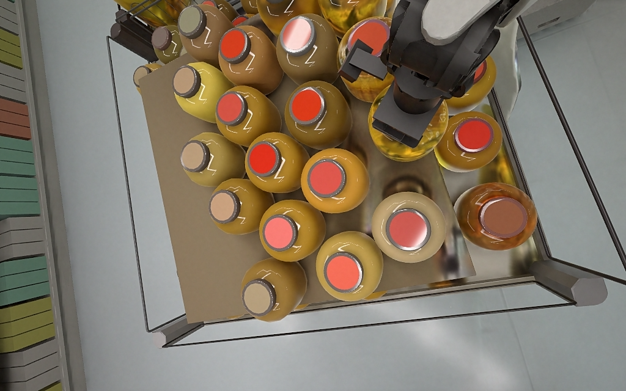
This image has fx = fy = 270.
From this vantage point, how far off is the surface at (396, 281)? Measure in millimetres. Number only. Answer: 546
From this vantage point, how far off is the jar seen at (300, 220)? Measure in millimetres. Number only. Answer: 494
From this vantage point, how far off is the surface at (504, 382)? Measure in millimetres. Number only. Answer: 1183
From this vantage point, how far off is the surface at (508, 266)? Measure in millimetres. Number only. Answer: 613
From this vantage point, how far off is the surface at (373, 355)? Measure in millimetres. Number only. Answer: 1361
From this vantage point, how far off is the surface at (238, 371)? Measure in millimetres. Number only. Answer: 1604
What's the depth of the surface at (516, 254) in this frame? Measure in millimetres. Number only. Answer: 609
